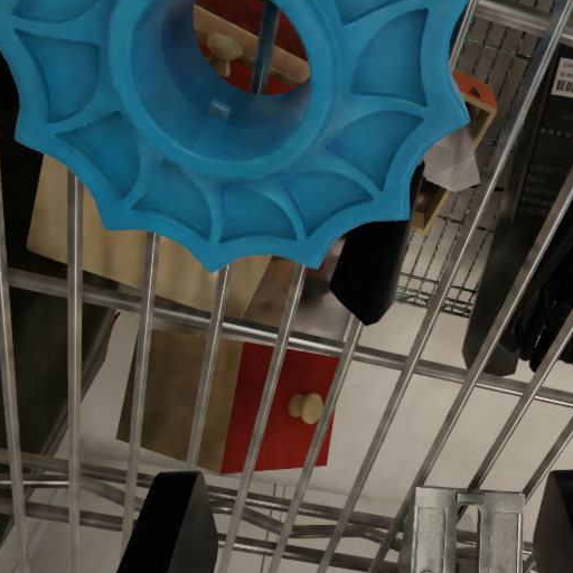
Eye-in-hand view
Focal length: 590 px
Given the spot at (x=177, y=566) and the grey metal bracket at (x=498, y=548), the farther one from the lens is the grey metal bracket at (x=498, y=548).
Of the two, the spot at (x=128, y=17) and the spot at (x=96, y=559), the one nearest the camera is the spot at (x=128, y=17).
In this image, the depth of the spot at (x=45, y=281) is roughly 7.1 inches.
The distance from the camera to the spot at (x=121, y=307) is 7.1 inches.
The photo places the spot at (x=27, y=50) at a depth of 4.1 inches.
